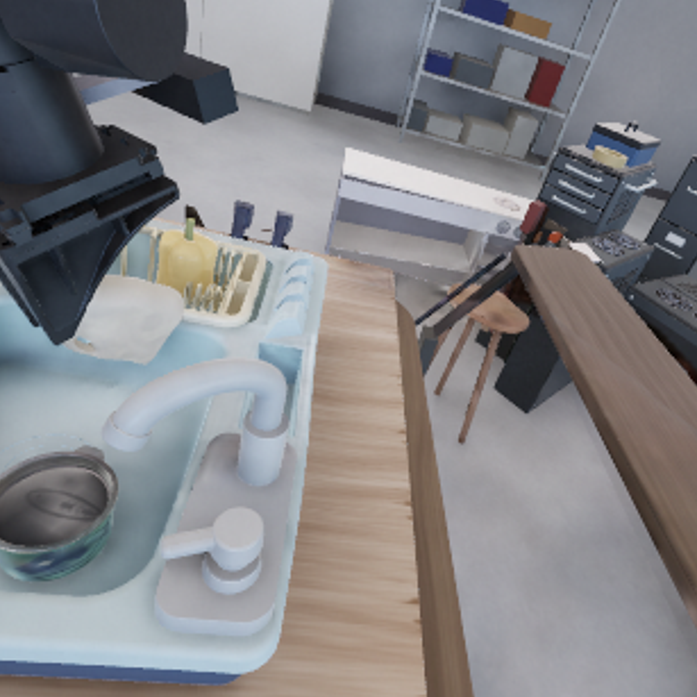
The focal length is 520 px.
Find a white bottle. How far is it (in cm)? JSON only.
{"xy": [121, 321], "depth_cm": 34.8}
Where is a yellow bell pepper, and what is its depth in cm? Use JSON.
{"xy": [194, 257], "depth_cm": 45.6}
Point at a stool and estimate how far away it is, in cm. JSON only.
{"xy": [509, 314], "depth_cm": 135.5}
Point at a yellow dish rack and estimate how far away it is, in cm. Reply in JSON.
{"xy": [246, 273], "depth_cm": 52.2}
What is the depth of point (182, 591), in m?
0.238
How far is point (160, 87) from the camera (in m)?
0.314
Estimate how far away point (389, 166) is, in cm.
213.0
